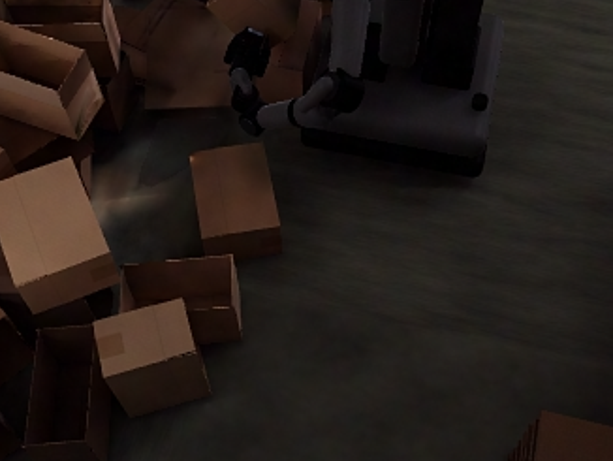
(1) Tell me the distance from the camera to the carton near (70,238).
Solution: That's 166 centimetres.
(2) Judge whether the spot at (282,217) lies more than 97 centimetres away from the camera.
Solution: Yes
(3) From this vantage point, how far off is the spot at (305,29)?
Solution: It's 222 centimetres away.
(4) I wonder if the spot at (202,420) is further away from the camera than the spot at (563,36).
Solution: No
